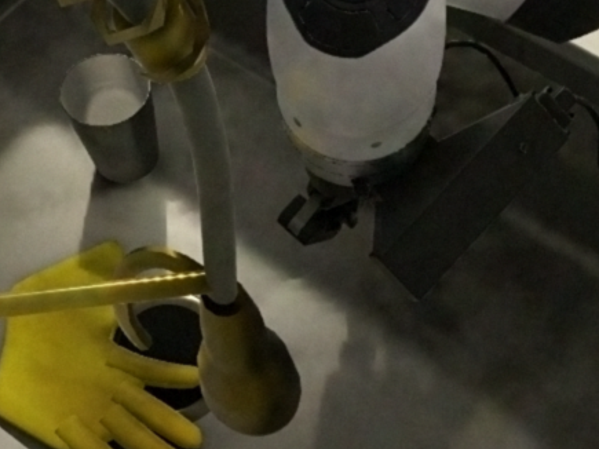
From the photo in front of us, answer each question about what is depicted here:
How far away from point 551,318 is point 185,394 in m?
0.287

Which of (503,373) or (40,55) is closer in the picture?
(503,373)

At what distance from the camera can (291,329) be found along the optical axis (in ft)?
2.598

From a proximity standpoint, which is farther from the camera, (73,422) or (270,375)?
(73,422)

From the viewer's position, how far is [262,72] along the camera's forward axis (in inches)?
36.02

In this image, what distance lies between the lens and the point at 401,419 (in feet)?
2.475

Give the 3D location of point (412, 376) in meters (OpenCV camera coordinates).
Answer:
(0.085, 0.115, 0.771)

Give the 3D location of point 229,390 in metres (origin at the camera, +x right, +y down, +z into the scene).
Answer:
(-0.028, 0.065, 0.404)

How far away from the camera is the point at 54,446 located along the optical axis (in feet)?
2.420

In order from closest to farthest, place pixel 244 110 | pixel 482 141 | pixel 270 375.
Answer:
pixel 270 375 → pixel 482 141 → pixel 244 110

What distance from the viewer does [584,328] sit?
2.587 ft

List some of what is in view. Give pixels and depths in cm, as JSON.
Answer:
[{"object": "yellow rubber glove", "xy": [40, 365], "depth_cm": 76.6}, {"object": "gold faucet", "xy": [237, 371], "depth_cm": 39.1}, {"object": "cup", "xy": [98, 113], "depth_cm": 85.2}]

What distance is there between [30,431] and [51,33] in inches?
14.92

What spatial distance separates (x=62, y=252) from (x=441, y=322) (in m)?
0.306

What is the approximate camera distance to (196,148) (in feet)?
0.895

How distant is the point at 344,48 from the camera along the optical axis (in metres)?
0.447

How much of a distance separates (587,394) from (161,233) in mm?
356

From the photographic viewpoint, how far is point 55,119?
89.4 cm
